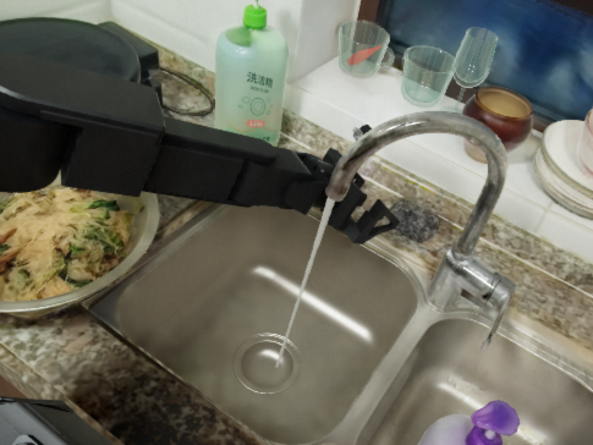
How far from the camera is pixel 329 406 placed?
89.9 cm

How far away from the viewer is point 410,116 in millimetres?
596

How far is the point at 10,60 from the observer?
0.539 meters

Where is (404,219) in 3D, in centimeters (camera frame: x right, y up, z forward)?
(17.3, 0.5, 89.4)

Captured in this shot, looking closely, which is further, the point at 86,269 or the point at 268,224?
the point at 268,224

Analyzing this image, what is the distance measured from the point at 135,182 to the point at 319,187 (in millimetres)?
230

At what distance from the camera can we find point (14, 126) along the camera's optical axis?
1.689ft

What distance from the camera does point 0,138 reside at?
0.519m

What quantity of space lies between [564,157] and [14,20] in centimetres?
93.1

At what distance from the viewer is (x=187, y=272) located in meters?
0.923

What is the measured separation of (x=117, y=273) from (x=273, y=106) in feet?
1.289

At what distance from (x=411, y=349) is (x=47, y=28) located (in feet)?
2.579

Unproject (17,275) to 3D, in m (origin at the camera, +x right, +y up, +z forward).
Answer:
(-0.343, -0.065, 0.724)

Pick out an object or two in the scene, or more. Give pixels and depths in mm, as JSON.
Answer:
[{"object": "chrome mixer tap", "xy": [477, 283], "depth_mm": 758}, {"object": "small glass cup", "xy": [430, 75], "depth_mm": 928}]

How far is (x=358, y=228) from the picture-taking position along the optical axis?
76.9 cm

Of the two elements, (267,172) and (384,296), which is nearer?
(267,172)

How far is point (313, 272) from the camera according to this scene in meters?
1.017

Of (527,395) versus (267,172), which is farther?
(527,395)
